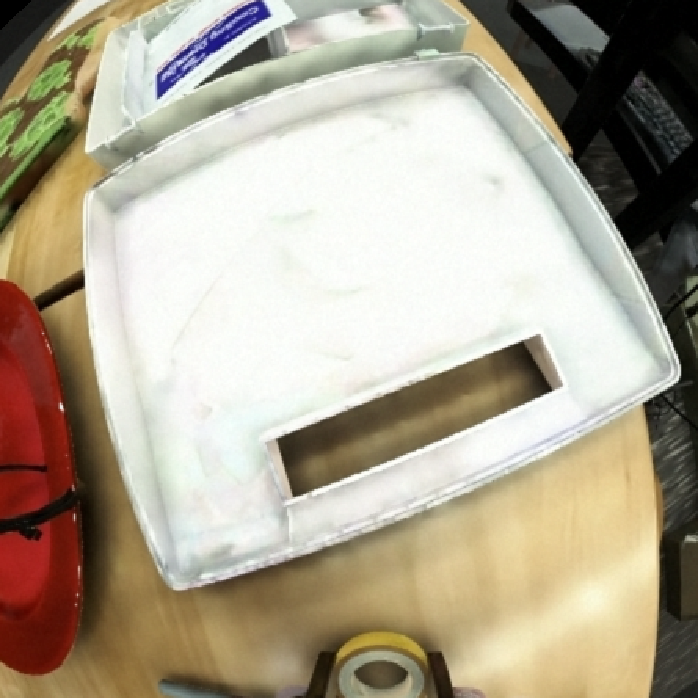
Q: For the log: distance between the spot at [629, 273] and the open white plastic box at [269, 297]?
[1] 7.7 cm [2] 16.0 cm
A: 2
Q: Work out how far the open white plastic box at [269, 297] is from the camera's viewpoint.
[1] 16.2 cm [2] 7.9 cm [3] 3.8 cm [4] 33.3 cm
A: 1
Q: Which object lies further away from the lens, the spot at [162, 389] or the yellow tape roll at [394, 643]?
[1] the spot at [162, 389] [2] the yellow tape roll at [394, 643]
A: 1
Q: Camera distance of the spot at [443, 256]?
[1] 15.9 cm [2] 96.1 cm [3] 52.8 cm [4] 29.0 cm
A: 1
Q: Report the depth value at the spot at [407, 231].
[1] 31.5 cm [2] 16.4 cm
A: 2
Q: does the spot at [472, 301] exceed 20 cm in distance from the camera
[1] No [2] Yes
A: 1
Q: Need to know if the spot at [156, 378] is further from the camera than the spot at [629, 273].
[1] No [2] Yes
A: 2
